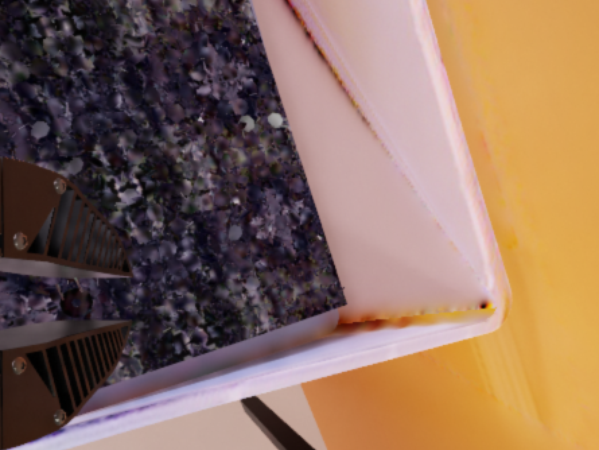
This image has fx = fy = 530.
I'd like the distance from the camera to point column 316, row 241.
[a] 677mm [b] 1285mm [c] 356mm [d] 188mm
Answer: [c] 356mm
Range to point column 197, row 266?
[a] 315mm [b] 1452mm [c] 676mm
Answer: [a] 315mm
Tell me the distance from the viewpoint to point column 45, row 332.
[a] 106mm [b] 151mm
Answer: [b] 151mm
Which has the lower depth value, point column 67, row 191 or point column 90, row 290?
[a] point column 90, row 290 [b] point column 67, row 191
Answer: [b] point column 67, row 191
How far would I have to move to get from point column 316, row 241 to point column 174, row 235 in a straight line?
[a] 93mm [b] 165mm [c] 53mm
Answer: [a] 93mm
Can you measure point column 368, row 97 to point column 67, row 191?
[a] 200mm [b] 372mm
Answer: [a] 200mm
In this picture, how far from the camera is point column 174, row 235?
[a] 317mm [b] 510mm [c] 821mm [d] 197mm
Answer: [a] 317mm
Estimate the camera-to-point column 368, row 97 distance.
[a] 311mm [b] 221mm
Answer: [a] 311mm
